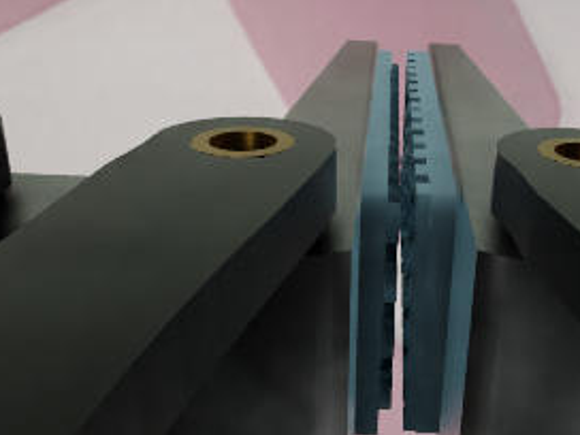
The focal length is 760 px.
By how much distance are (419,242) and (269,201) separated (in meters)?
0.023

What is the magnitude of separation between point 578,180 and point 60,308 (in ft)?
0.087

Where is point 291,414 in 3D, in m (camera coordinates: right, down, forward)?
(0.000, 0.012, 0.046)

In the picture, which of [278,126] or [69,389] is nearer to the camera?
[69,389]

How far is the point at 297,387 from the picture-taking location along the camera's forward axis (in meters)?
0.045

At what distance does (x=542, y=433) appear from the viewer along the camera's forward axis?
45 millimetres

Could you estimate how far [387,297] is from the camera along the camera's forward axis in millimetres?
60

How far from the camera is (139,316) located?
2.7 cm

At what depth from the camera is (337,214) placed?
4.7cm

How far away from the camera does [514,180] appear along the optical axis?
42 mm

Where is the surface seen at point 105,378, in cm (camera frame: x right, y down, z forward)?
(-0.5, 0.5, 2.4)

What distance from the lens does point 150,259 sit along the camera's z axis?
1.23 inches

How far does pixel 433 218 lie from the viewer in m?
0.055

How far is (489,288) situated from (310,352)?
0.036ft

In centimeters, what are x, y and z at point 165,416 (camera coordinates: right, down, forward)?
(-0.4, 0.7, 2.7)

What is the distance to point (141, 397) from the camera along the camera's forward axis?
25 mm
